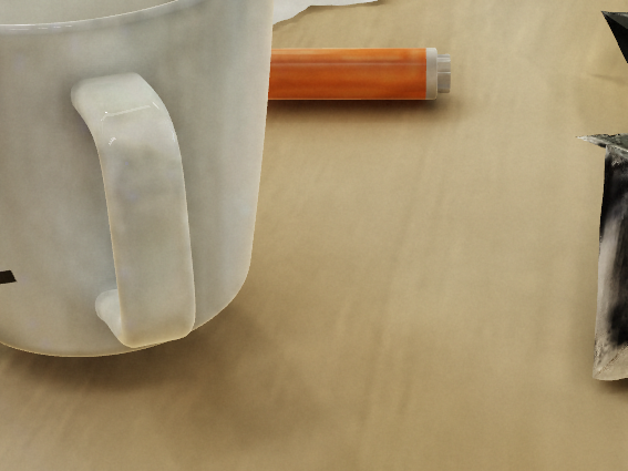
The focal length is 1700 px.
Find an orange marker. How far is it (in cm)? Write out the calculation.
Pixel: (342, 71)
Endpoints: (359, 47), (359, 99)
Apparent span = 99 - 47 = 52 px
True span ≈ 1.6 cm
Distance from the camera = focal length · true span / apparent span = 1700 · 1.6 / 52 = 52.3 cm
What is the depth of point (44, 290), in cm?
37.7
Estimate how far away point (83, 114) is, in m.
0.329
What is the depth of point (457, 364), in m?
0.410
